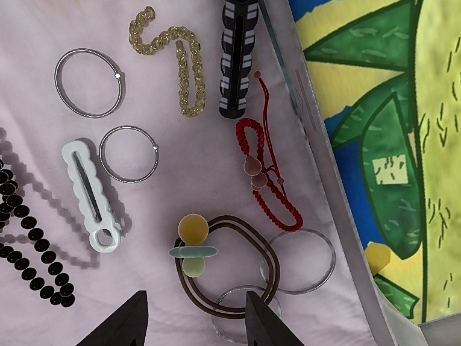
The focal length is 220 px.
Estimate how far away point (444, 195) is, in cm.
11.4
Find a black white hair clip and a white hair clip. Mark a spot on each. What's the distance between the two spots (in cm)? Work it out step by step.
Black white hair clip: at (232, 107), depth ≈ 11.1 cm
White hair clip: at (71, 149), depth ≈ 11.0 cm
Difference in the image plane ≈ 8.3 cm
Depth difference = 11.1 - 11.0 = 0.1 cm
Straight-line distance = √(difference in the image plane² + depth difference²) = √(8.3² + 0.1²) = 8.3 cm
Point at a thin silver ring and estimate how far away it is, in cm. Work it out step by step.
Location: (102, 141)
Edge pixels: (98, 154), (158, 154)
Size in pixels = 158 - 98 = 60 px
Actual size ≈ 3.1 cm
Depth = focal length · actual size / size in pixels = 220 · 3.1 / 60 = 11.4 cm
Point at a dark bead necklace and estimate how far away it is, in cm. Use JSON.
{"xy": [9, 203], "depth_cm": 10.3}
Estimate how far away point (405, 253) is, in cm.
12.1
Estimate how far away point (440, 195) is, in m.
0.11
